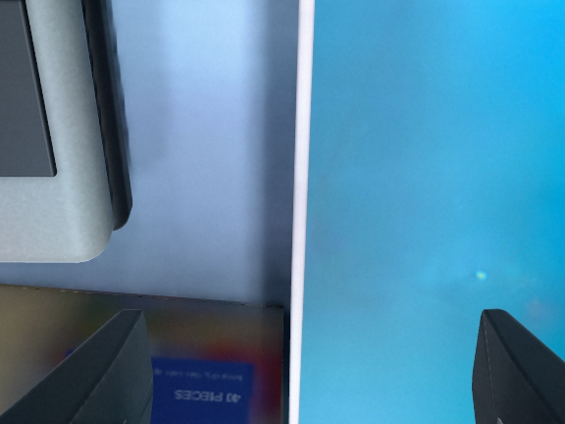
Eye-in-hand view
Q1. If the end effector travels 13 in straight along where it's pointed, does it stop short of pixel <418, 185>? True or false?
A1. False.

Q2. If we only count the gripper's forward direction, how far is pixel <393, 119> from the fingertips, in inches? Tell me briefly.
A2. I'd say 7.0 in.

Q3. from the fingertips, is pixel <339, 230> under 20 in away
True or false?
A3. True.

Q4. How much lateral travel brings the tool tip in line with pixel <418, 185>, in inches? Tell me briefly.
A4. Looks like 1.5 in right.

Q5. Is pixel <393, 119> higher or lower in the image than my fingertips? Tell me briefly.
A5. In the image, pixel <393, 119> appears higher than the fingertips.

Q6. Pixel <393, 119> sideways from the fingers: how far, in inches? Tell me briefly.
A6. 1.1 in right, approximately.

